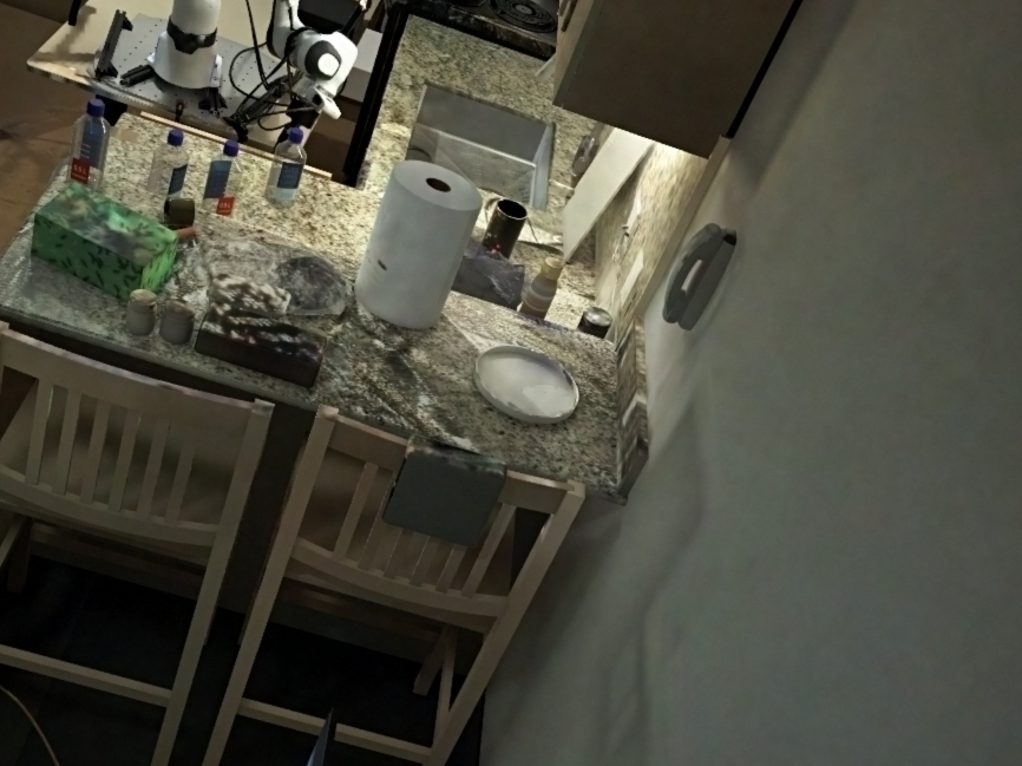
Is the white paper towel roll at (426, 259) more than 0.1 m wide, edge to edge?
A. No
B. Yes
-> B. Yes
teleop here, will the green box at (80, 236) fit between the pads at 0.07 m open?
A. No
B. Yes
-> A. No
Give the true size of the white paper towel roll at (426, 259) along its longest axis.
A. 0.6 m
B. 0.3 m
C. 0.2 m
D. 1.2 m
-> B. 0.3 m
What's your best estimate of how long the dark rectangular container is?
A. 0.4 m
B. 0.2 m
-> B. 0.2 m
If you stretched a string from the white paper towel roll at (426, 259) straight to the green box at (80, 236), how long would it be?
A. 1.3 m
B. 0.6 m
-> B. 0.6 m
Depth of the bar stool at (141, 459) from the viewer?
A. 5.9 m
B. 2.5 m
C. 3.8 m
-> B. 2.5 m
